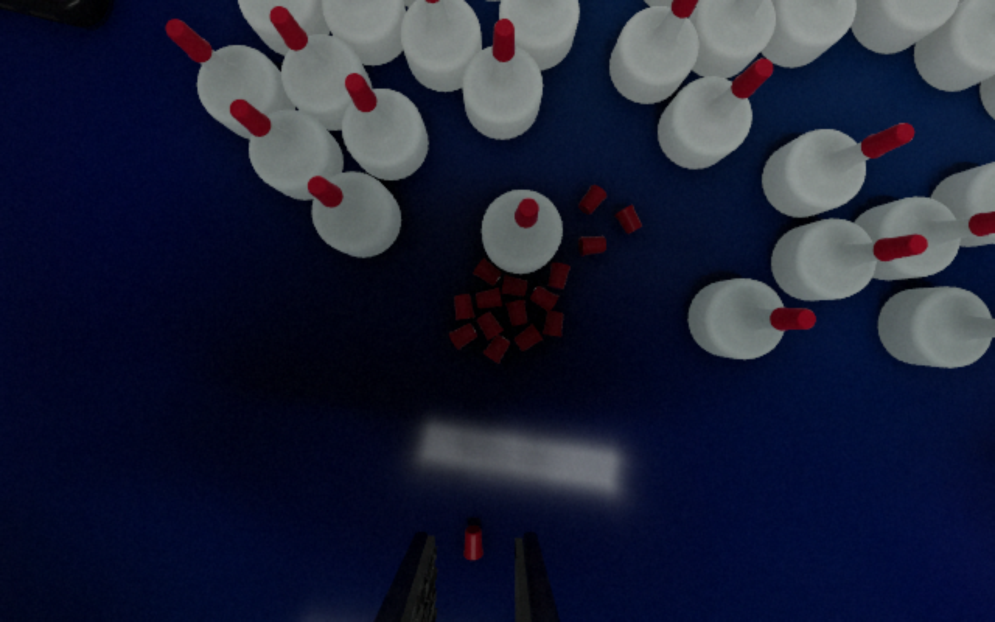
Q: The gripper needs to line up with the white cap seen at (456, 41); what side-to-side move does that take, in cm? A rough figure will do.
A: left: 1
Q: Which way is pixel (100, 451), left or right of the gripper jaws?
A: left
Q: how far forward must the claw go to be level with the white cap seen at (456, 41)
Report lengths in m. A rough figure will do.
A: 0.03
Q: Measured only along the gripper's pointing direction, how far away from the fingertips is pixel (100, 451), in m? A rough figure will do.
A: 0.05
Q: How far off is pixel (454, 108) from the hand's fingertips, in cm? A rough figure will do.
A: 18
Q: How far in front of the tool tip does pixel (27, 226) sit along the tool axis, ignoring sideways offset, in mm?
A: 47
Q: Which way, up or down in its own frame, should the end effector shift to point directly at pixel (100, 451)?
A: up
